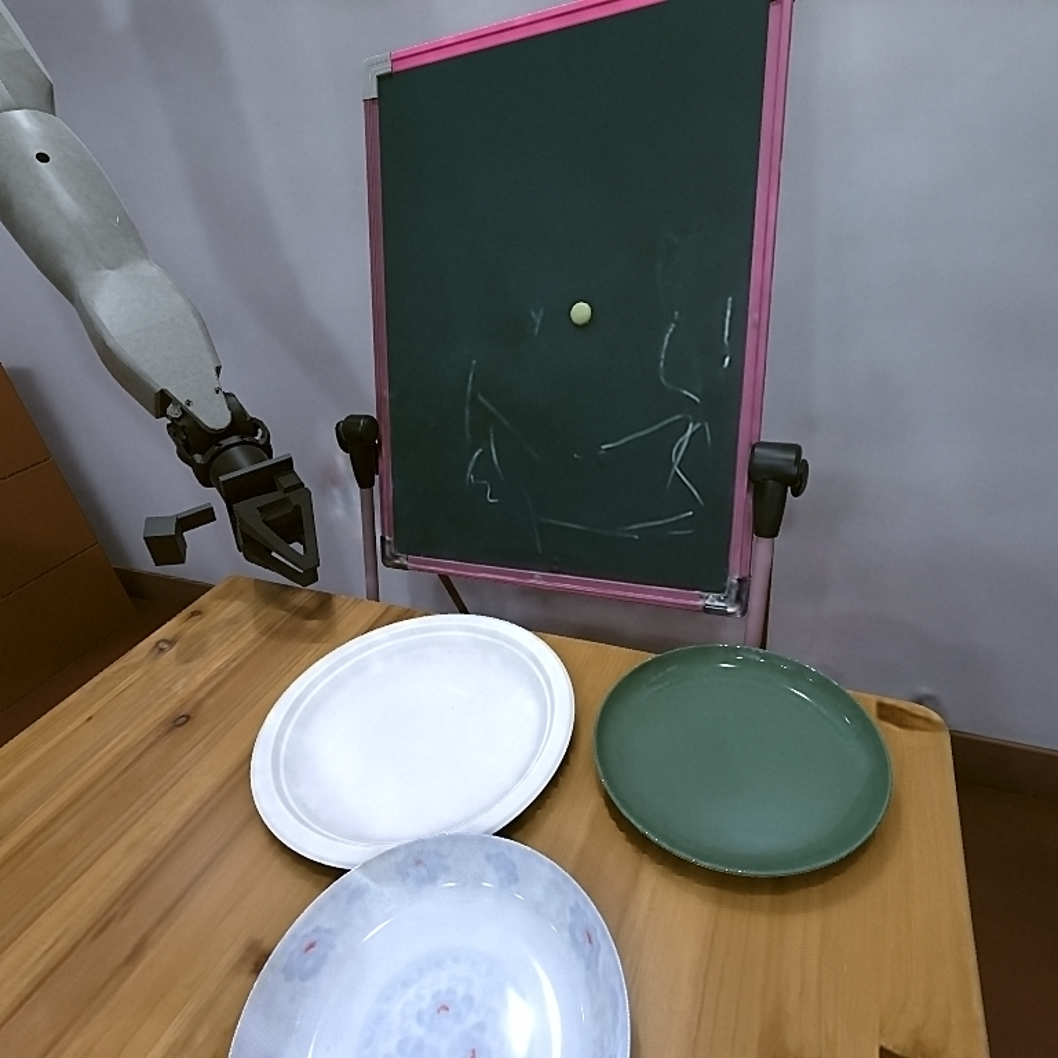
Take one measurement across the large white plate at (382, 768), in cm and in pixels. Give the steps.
Real size ≈ 22.9 cm
Edges: (250, 775), (574, 696)
Size in pixels = √((574 - 250)² + (775 - 696)²) = 333 px
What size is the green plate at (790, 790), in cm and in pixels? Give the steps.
Real size ≈ 18.0 cm
Edges: (595, 760), (891, 760)
Size in pixels = 891 - 595 = 296 px
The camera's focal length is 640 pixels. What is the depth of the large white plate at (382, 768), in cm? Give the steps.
Distance = focal length × real size / size in pixels = 640 × 22.9 / 333 = 44.0 cm
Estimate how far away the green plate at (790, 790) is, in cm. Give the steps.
Distance = focal length × real size / size in pixels = 640 × 18.0 / 296 = 38.9 cm
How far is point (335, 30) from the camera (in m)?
0.90
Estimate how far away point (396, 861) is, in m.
0.36
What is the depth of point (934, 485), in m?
0.90
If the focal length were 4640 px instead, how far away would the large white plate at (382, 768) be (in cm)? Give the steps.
Distance = focal length × real size / size in pixels = 4640 × 22.9 / 333 = 319.1 cm
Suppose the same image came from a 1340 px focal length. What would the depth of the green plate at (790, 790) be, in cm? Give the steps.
Distance = focal length × real size / size in pixels = 1340 × 18.0 / 296 = 81.5 cm
